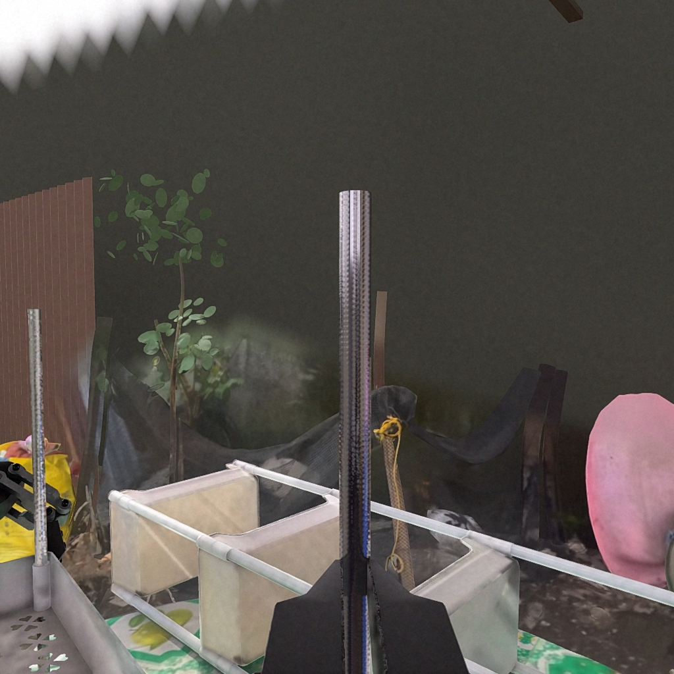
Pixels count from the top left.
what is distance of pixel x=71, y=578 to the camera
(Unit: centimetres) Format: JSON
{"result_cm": 36.1}
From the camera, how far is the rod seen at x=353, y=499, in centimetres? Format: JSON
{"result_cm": 13.3}
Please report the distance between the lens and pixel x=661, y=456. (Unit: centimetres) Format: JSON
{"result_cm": 174.6}
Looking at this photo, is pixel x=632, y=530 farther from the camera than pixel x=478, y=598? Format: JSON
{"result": true}
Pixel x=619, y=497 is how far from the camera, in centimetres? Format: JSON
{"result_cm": 178.8}
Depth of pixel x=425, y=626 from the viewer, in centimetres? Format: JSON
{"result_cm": 9.7}
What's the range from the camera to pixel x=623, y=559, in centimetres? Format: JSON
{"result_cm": 178.5}
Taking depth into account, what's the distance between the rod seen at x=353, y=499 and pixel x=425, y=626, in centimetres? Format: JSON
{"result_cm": 4.0}
